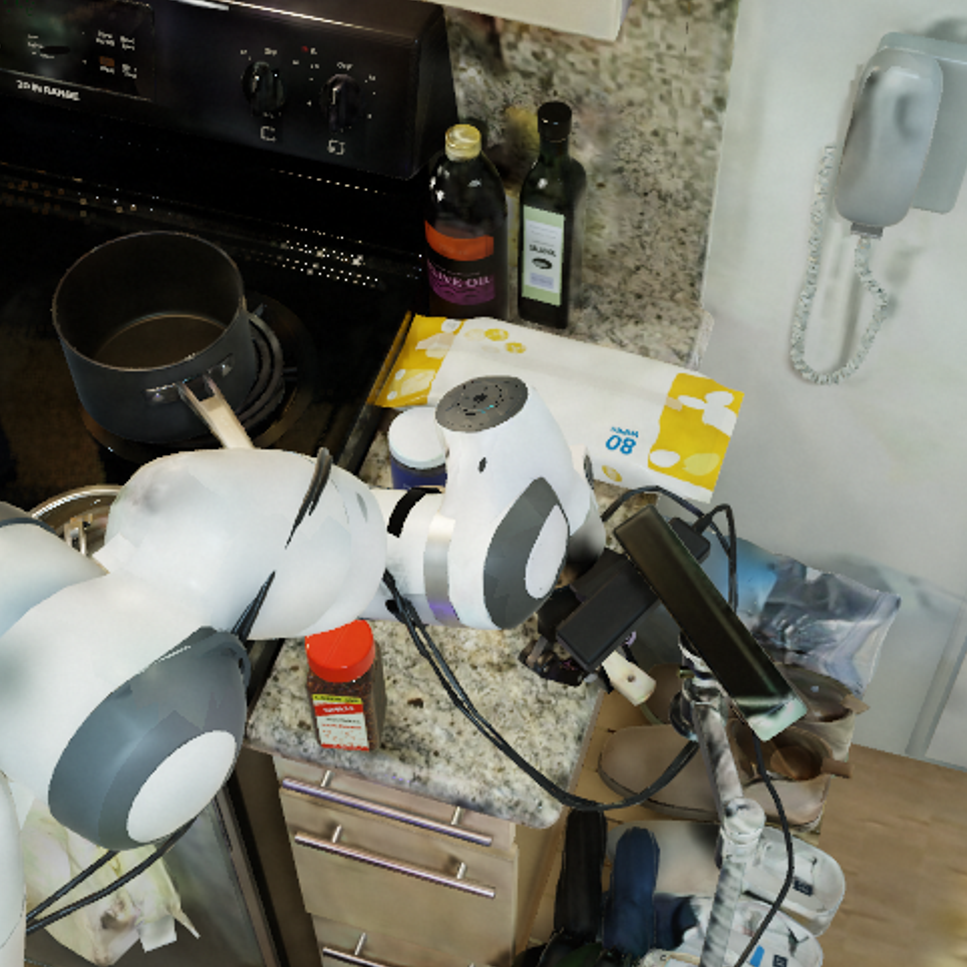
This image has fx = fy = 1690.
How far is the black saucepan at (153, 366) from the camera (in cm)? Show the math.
Physical size ~ 20.4 cm
Endpoints: (153, 231), (153, 443)
Apparent size = 443 - 231 = 212 px
Depth = focal length * physical size / apparent size = 1690 * 20.4 / 212 = 162.6 cm
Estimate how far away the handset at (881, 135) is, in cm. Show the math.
Physical size ~ 7.3 cm
Endpoints: (846, 127), (928, 147)
Apparent size = sqrt((928 - 846)**2 + (147 - 127)**2) = 84 px
Depth = focal length * physical size / apparent size = 1690 * 7.3 / 84 = 146.9 cm
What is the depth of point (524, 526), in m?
1.171
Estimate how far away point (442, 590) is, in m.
1.170
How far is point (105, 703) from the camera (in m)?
0.805
